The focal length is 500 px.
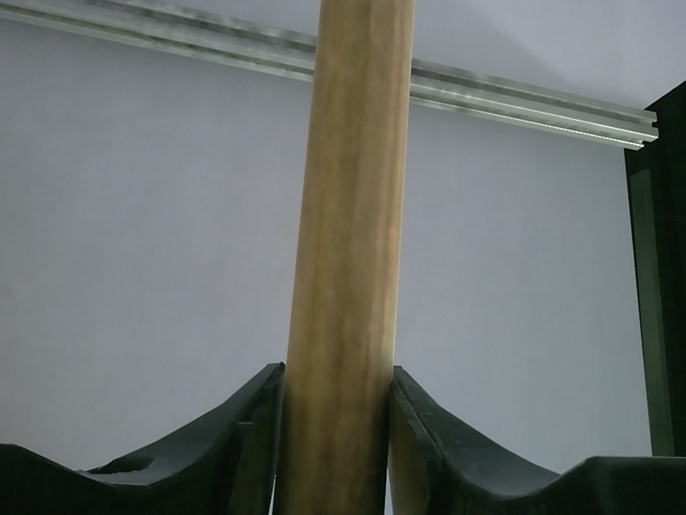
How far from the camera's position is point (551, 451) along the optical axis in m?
0.433

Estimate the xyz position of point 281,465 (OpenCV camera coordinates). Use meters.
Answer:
(-0.015, 0.050, 0.122)

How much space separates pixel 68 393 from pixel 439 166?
36.9 cm

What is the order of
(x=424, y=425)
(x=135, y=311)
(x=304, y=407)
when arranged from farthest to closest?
(x=135, y=311), (x=304, y=407), (x=424, y=425)

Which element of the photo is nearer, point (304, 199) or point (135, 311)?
point (304, 199)

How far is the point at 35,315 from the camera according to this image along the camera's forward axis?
37.2cm

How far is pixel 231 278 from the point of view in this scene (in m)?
0.412

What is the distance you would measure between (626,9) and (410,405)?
428mm

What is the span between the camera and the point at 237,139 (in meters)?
0.447

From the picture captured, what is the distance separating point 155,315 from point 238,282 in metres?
0.069

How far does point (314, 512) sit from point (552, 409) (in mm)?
388

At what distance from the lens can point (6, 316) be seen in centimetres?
36.7

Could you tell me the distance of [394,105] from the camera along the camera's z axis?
13.5 cm

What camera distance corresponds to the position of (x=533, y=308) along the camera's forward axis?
46.7 cm

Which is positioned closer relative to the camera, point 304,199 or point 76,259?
point 304,199

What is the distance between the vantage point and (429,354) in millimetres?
432

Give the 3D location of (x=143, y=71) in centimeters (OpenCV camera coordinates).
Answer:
(-17.8, -16.6, 44.5)
